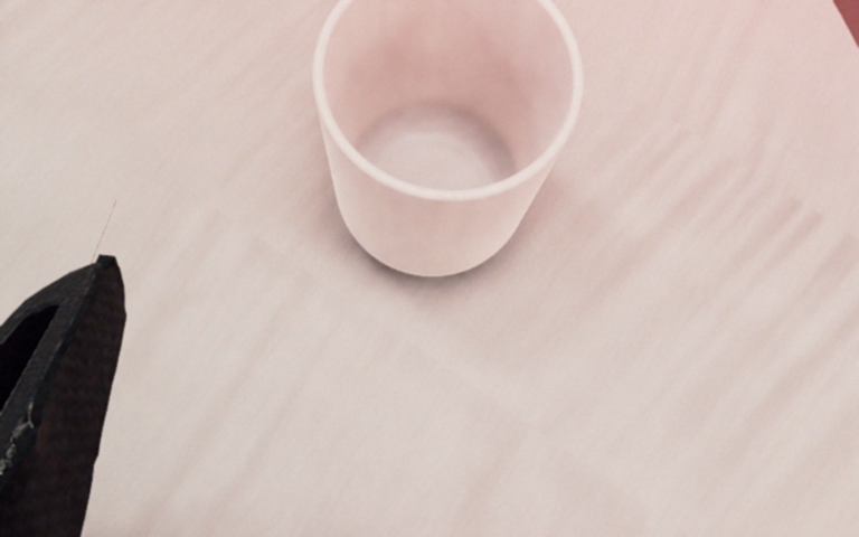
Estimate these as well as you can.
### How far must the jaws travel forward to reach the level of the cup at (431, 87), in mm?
Approx. 232 millimeters.

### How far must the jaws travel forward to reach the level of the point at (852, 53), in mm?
Approx. 281 millimeters.

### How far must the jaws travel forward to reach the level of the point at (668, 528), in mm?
Approx. 132 millimeters.

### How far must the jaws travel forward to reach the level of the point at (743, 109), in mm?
Approx. 259 millimeters.

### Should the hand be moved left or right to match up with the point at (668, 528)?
Right.

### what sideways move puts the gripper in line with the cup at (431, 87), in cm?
1.6 centimeters to the left.

